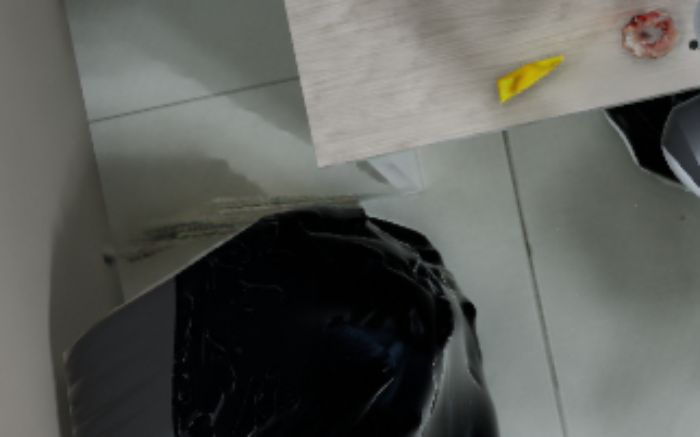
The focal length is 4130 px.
The camera depth at the spot at (475,398) is 5.2m.
In the real scene, the spot at (475,398) and the spot at (653,155) are separated by 0.5m, point to point.
The depth of the spot at (453,101) is 4.7m.
From the viewpoint of this photo, the spot at (240,329) is 4.8m away.
The distance from the camera to the spot at (653,155) comes out to 5.4m.
